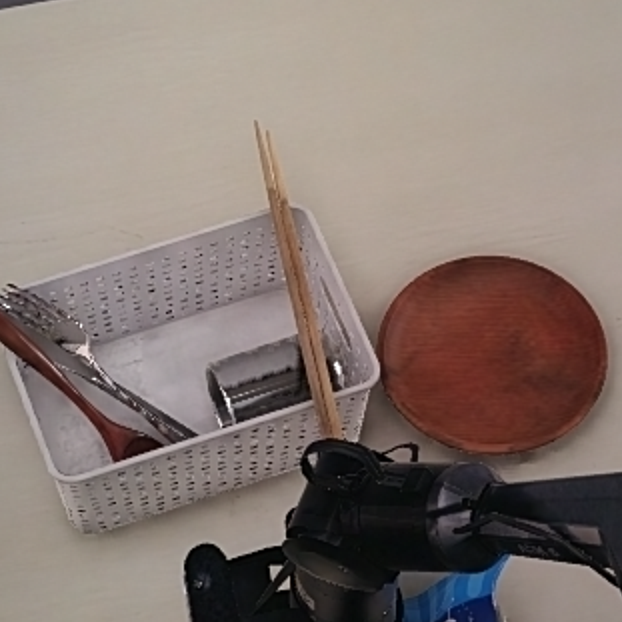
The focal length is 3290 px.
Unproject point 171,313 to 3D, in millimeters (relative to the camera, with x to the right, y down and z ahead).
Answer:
(-92, 1, 2162)

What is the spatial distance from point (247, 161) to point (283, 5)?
135 millimetres

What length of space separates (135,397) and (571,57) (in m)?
0.421

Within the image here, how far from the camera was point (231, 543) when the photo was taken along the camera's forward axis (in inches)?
82.21

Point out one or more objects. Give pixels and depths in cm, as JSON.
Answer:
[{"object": "brown plate", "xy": [441, 341], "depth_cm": 215.4}, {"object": "reddish-brown utensil", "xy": [137, 445], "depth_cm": 209.9}, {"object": "silver table knife", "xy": [49, 347], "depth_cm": 207.7}]

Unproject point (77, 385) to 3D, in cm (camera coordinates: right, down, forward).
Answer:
(-15.3, 4.8, 214.7)

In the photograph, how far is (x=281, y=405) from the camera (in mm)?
2069

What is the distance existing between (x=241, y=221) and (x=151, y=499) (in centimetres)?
18.8

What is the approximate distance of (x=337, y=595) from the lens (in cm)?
177.7

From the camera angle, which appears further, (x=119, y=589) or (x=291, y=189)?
(x=291, y=189)

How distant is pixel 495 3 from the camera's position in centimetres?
231.2

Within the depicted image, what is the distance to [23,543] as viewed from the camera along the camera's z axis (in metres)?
2.089

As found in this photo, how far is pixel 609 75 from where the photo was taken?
227.9 cm

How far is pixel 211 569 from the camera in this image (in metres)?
1.850

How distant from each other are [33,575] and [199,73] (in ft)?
1.316

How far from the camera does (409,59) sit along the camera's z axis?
2.286m

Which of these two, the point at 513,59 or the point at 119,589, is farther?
the point at 513,59

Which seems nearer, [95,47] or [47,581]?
[47,581]
